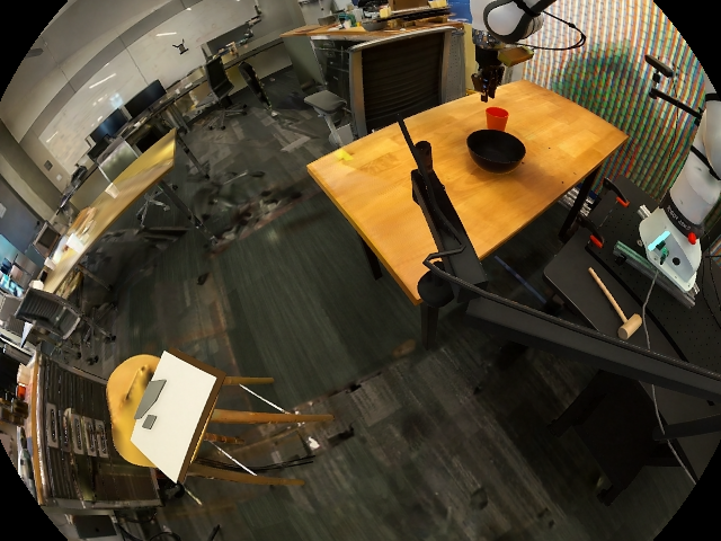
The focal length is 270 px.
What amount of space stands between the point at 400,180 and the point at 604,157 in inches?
29.73

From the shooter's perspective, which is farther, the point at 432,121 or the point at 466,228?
the point at 432,121

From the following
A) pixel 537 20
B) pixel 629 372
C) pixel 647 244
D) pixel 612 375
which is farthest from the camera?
pixel 612 375

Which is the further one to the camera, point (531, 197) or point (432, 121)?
point (432, 121)

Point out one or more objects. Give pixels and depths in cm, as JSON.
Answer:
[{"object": "stool", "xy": [223, 475], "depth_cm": 57.0}, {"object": "clipboard", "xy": [157, 415], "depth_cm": 42.6}, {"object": "wooden mallet", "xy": [628, 329], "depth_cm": 36.2}, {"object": "black bowl", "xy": [509, 154], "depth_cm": 67.9}]

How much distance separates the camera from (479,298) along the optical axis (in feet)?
0.693

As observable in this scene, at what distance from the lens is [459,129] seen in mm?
811

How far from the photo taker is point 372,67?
753mm

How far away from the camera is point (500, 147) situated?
2.281 ft

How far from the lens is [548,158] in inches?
26.17

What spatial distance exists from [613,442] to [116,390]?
1.731 m

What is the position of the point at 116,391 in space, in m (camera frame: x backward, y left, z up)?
(-0.498, 0.683, -0.339)

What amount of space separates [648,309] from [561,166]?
487 millimetres

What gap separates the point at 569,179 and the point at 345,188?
669 millimetres

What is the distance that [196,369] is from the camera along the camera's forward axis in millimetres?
470

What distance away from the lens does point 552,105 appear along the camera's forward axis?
824 mm

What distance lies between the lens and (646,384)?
313mm

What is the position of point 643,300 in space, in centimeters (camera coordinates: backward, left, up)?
(-38.8, -65.5, -6.9)
